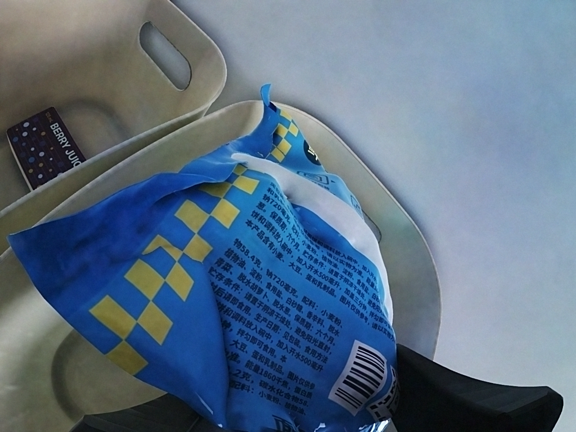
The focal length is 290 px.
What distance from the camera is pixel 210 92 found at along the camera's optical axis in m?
0.15

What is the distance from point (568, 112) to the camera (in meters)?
0.09

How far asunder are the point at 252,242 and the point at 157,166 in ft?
0.23

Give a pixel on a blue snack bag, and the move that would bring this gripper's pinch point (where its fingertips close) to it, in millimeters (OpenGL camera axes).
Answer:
(283, 329), offset (-11, 30, 30)

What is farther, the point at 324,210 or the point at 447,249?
the point at 447,249

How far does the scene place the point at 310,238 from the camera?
9.4 centimetres

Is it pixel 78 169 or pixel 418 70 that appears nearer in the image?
pixel 78 169

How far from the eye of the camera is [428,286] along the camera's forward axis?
0.576 feet

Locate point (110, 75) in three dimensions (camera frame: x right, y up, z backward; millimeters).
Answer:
(-166, 132, -211)

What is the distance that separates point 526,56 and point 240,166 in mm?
151

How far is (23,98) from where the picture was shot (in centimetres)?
16.2

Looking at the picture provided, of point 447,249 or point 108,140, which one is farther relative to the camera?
point 108,140

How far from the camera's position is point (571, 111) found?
0.09m

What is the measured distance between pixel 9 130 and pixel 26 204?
17.4cm

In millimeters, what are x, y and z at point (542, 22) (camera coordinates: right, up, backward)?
(126, 96, -77)

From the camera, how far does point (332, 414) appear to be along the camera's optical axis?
67mm

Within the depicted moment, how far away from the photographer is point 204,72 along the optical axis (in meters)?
0.16

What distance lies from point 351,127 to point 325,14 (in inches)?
2.84
